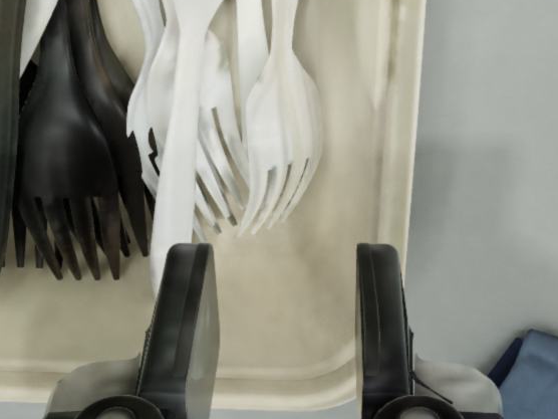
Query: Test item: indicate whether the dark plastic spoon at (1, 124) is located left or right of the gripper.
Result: Left.
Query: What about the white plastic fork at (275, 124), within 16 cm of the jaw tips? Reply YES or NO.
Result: YES.
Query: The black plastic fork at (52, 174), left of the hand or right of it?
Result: Left.
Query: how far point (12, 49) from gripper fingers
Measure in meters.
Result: 0.116 m.
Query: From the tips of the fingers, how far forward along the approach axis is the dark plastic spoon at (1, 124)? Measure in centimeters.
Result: 9.5 cm.
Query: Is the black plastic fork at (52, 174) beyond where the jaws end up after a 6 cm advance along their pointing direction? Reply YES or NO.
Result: YES.
